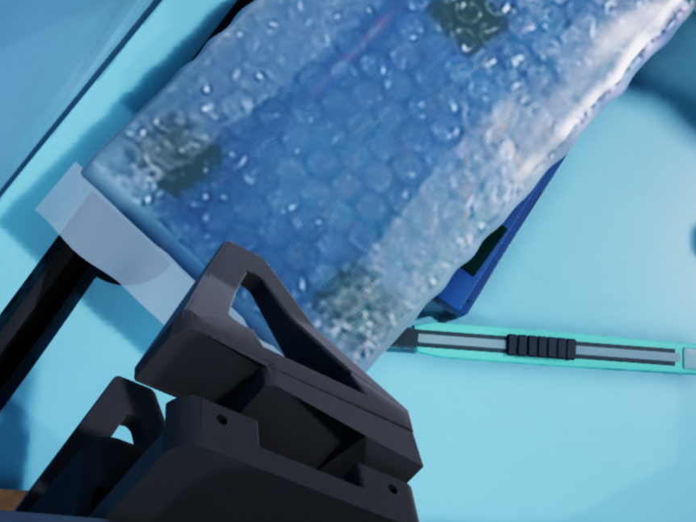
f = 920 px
What's the camera's distance to the green cutter knife at x=572, y=349? (in centimetres) Just the number.
Answer: 36.8
Let me know the depth of the spot at x=364, y=156. (in centimetres) Just the number.
Answer: 33.6
Report the point-to-point distance between the green cutter knife at x=572, y=349 and the spot at x=287, y=103. (in centimetres) Just the number.
Answer: 14.9
I'd like the distance from the camera to the spot at x=413, y=427. (in centimetres) Just the number.
Answer: 36.6
Between the spot at x=373, y=443 and the spot at x=683, y=449, what's the distance? (in centimetres) Just the number.
Answer: 21.5
distance camera the spot at x=373, y=443
(in centimetres) Just the number.
Answer: 20.8
